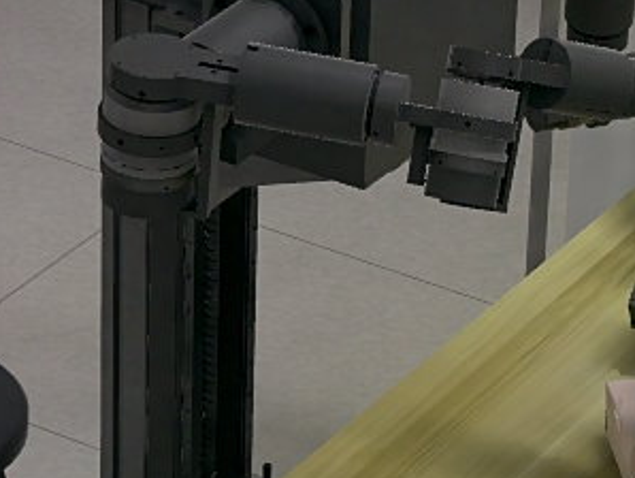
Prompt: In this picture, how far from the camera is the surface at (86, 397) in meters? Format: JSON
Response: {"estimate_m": 5.94}

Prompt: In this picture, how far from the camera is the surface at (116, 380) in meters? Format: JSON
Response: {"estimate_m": 4.82}

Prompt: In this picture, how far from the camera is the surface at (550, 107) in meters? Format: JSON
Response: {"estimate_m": 4.14}

